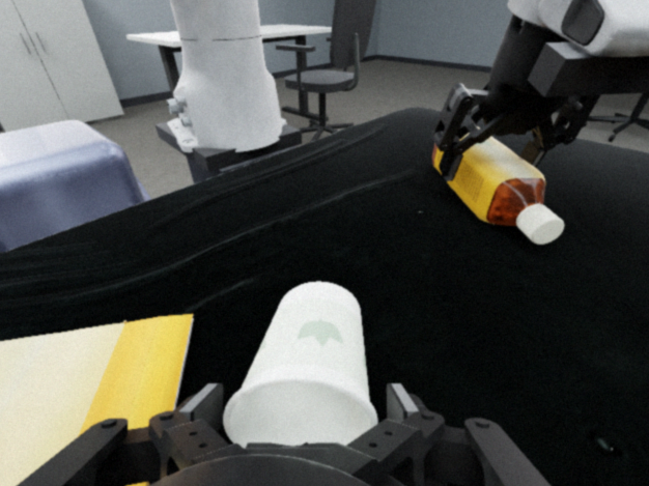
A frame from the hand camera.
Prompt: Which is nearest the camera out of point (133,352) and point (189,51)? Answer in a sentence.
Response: Point (133,352) is nearer the lens.

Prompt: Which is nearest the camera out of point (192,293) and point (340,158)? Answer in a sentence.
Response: Point (192,293) is nearer the lens.

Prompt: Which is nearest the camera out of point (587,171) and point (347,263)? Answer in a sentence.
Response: Point (347,263) is nearer the lens.

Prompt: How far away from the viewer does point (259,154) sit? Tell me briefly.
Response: About 20.0 in from the camera.

